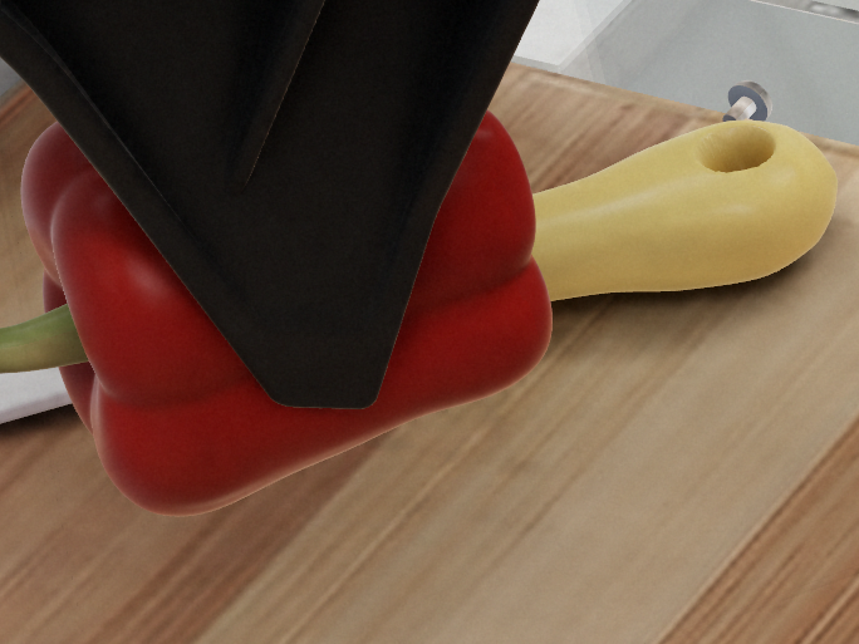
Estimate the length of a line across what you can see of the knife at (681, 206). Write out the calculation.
Real span ≈ 2.2 cm
Edges: (665, 141), (702, 287)
Apparent span = √((702 - 665)² + (287 - 141)²) = 151 px
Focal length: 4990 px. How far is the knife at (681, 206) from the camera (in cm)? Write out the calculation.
Depth = focal length × real span / apparent span = 4990 × 2.2 / 151 = 72.7 cm
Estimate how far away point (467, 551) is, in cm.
66.9
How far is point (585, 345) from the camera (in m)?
0.699
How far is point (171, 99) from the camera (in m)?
0.540
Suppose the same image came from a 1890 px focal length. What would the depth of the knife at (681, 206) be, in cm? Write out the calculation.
Depth = focal length × real span / apparent span = 1890 × 2.2 / 151 = 27.5 cm
